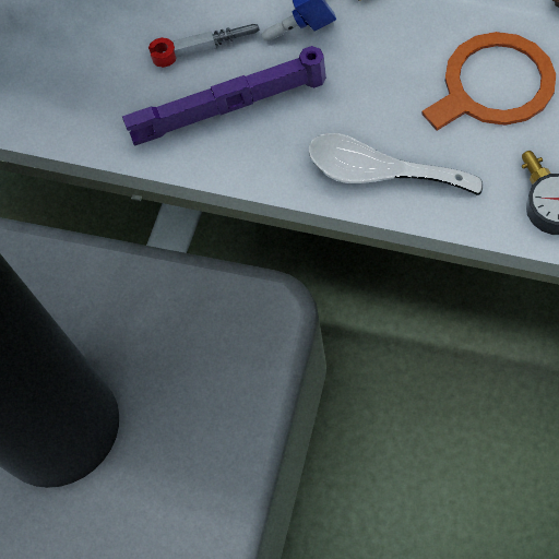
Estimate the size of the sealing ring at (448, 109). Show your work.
Physical size ≈ 8.9 cm
Edge pixels: (445, 82), (555, 74)
Size in the image = √((555 - 445)² + (82 - 74)²) = 110 px
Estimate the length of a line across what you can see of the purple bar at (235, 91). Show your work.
Physical size ≈ 16.0 cm
Edge pixels: (126, 128), (324, 63)
Size in the image = √((324 - 126)² + (128 - 63)²) = 208 px
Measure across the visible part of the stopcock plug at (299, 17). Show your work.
Physical size ≈ 6.1 cm
Edge pixels: (262, 38), (326, 3)
Size in the image = √((326 - 262)² + (38 - 3)²) = 73 px
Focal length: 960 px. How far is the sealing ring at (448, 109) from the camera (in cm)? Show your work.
Distance from the camera = focal length × physical size / size in the image = 960 × 8.9 / 110 = 77.7 cm
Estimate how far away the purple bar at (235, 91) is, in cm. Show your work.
Distance from the camera = focal length × physical size / size in the image = 960 × 16.0 / 208 = 73.8 cm
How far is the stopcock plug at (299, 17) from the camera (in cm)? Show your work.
Distance from the camera = focal length × physical size / size in the image = 960 × 6.1 / 73 = 80.2 cm
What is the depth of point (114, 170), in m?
0.740
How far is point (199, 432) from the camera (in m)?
1.010
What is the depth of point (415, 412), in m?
1.277
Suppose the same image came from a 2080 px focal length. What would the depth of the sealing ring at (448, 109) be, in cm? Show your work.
Distance from the camera = focal length × physical size / size in the image = 2080 × 8.9 / 110 = 168.3 cm
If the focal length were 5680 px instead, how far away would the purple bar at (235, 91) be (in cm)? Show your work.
Distance from the camera = focal length × physical size / size in the image = 5680 × 16.0 / 208 = 436.9 cm
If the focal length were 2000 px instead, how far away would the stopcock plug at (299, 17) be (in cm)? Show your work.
Distance from the camera = focal length × physical size / size in the image = 2000 × 6.1 / 73 = 167.1 cm
